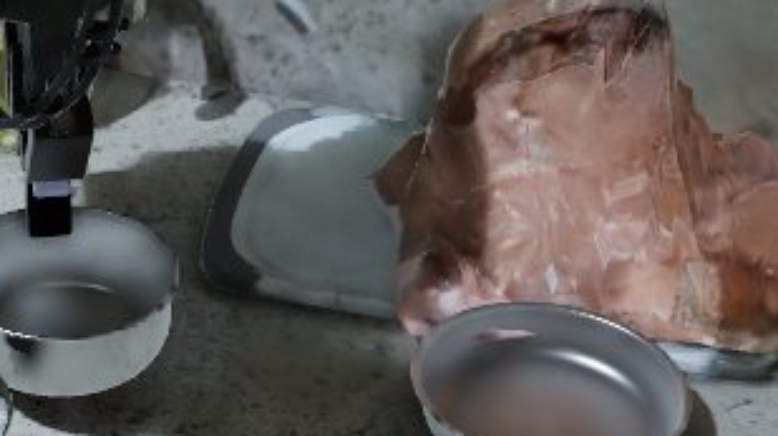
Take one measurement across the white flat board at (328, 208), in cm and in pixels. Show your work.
Real size ≈ 9.9 cm
Opposite edges: (216, 190), (392, 219)
Apparent size = √((392 − 216)² + (219 − 190)²) = 178 px
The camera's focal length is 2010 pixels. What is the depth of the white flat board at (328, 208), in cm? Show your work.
Depth = focal length × real size / apparent size = 2010 × 9.9 / 178 = 111.8 cm
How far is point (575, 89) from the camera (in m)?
1.010
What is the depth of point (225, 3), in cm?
120.2
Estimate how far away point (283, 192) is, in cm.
112.3
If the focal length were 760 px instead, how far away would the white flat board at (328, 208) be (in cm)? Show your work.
Depth = focal length × real size / apparent size = 760 × 9.9 / 178 = 42.3 cm
